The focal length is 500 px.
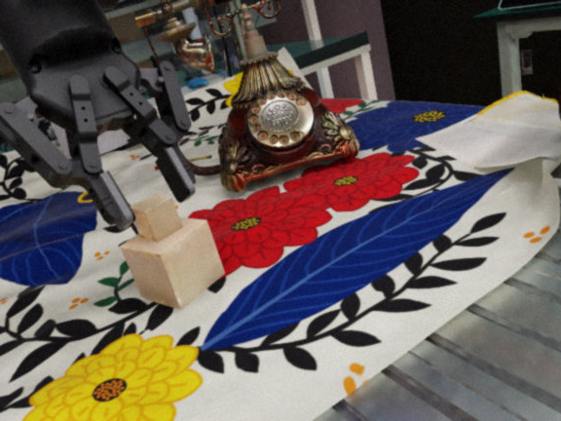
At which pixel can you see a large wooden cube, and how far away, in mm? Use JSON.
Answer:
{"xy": [188, 263], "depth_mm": 440}

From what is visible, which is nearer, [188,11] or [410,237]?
[410,237]

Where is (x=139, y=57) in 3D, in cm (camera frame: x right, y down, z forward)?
(-54.5, -59.0, 193.1)

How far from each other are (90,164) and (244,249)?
21.5cm

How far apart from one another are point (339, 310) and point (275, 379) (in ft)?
0.257

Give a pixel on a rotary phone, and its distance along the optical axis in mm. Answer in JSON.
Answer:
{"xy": [261, 111], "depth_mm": 621}

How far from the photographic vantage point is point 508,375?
302mm

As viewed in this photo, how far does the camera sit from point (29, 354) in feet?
1.405

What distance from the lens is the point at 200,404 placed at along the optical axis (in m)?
0.325

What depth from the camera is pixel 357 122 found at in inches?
31.54

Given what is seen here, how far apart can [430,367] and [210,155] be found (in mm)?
594

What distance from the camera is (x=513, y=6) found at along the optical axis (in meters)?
1.388

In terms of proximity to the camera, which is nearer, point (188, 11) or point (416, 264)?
point (416, 264)

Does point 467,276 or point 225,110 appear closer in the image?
point 467,276

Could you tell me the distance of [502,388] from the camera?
28.6cm

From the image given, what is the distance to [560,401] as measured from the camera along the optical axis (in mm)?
277

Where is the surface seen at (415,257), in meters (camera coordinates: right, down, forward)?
(0.111, 0.039, 0.422)

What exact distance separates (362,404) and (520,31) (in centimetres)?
137.9

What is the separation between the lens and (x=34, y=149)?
1.025 feet
